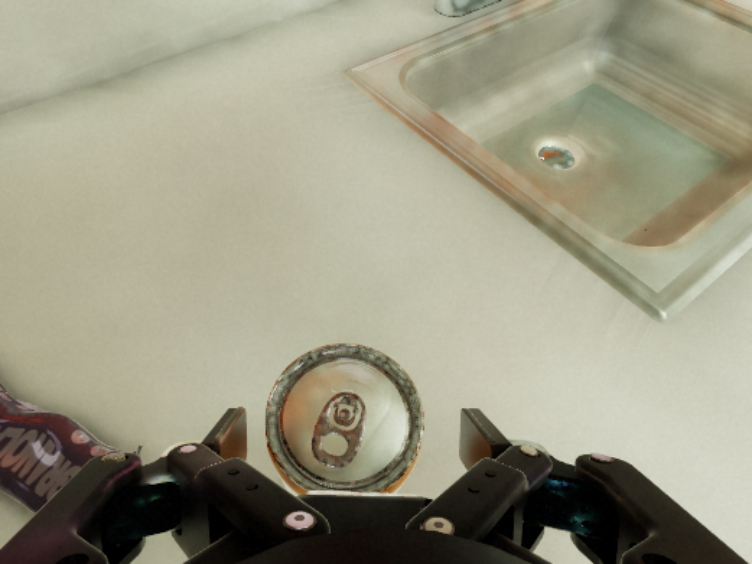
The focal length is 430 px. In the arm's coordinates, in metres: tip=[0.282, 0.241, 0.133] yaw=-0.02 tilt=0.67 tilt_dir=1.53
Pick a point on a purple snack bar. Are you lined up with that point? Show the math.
Purple snack bar: pixel (18, 447)
Where the gripper would land if lowered straight down: (349, 450)
Error right in the image ≈ -0.173 m
Error up in the image ≈ 0.000 m
Image right, in the arm's axes = (cos(yaw), sin(yaw)) = (cos(-0.02), sin(-0.02)) = (1.000, -0.020)
Image up, in the arm's axes = (-sin(yaw), cos(yaw)) = (0.020, 1.000)
Move = error right × image right + error up × image up = -0.173 × (1.000, -0.020) + 0.000 × (0.020, 1.000) = (-0.173, 0.003) m
Target = tip + move = (0.282, 0.241) + (-0.173, 0.003) = (0.109, 0.244) m
Distance to move = √((-0.173)² + 0.003²) = 0.173 m
Lined up (within 0.02 m)? 0.173 ≥ 0.02, so no
